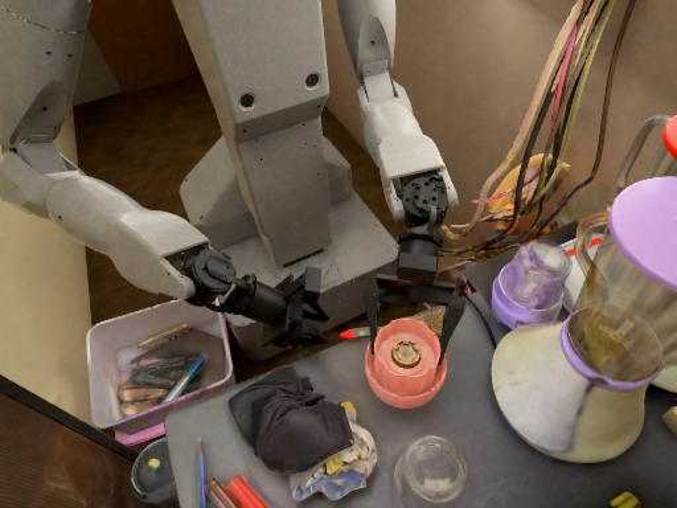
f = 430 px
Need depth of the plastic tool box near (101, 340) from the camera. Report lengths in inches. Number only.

42

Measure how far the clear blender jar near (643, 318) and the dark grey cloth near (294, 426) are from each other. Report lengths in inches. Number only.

17

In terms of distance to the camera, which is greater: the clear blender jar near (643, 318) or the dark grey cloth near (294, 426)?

dark grey cloth

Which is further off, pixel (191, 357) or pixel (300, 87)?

pixel (191, 357)

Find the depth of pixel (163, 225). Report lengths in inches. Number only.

25

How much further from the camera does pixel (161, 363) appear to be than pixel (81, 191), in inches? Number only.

15

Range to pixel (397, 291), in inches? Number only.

24

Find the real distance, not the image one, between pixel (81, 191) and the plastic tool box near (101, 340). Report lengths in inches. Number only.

21

